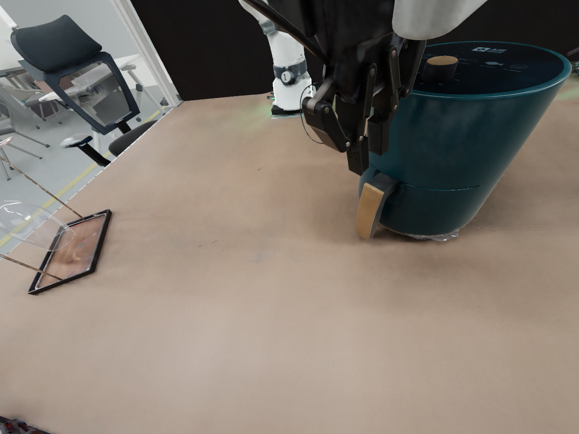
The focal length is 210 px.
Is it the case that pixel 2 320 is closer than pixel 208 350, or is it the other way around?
pixel 208 350

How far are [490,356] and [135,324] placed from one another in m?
0.56

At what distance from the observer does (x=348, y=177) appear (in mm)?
556

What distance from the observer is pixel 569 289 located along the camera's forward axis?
1.026 feet

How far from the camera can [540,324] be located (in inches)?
11.48

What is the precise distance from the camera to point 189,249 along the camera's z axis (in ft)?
1.59

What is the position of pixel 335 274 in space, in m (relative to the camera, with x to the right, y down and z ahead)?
(0.085, 0.106, 0.390)

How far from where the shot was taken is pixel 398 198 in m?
0.34

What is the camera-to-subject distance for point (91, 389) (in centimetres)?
33.5

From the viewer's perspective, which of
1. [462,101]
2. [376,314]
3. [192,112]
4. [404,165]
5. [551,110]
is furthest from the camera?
[192,112]

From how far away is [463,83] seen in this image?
24.4 centimetres

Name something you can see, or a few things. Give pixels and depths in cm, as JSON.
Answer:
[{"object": "rectangular rack", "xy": [78, 265], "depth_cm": 50.4}, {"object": "clear glass cup", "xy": [43, 229], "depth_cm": 44.3}, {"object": "office chair", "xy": [117, 146], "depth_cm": 161.2}]

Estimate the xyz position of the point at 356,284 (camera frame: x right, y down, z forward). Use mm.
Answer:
(118, 119, 372)

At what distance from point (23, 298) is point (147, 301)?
0.31 metres

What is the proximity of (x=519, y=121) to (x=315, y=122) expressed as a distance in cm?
24.1

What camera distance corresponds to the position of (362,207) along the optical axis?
360 millimetres

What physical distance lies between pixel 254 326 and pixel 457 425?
286 millimetres
